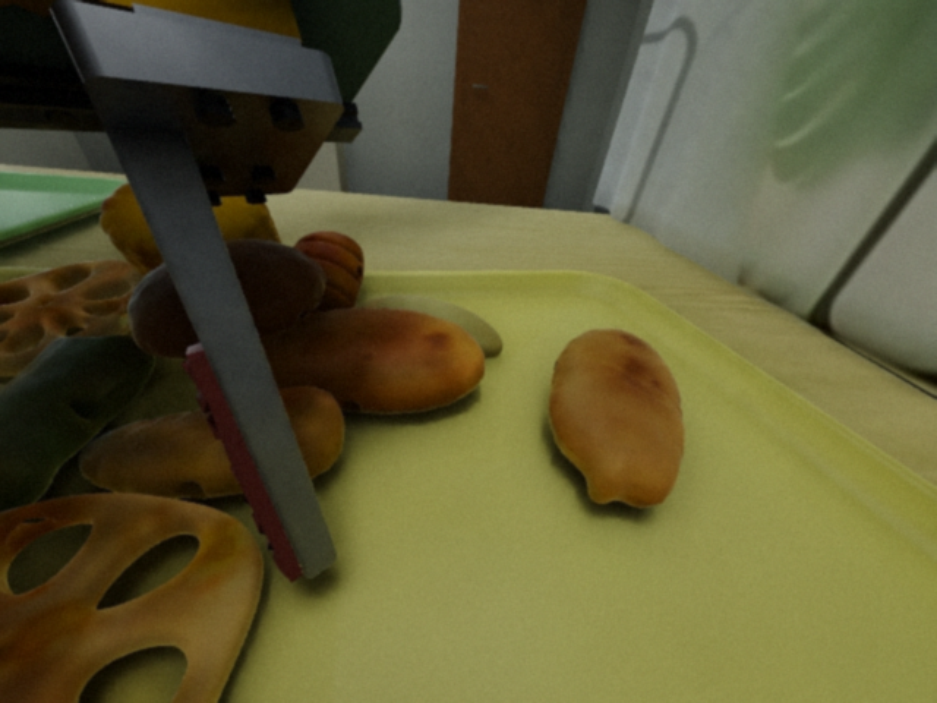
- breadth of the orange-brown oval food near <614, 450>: 0.04 meters
